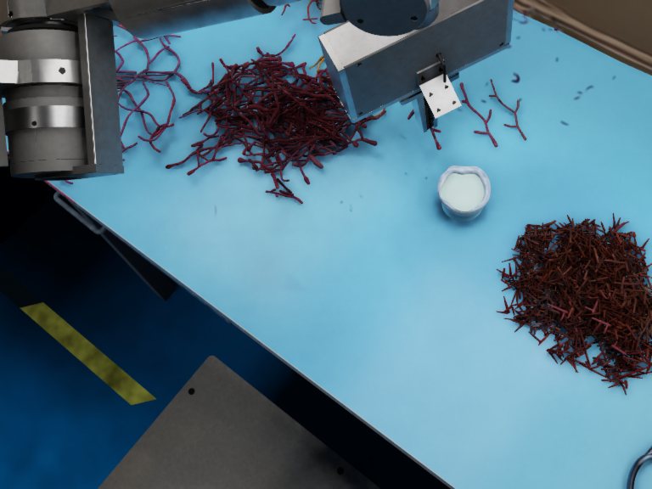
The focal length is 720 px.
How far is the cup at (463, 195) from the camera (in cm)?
75.9
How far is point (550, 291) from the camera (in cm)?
72.7
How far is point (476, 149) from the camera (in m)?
0.807
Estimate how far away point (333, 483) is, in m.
0.981
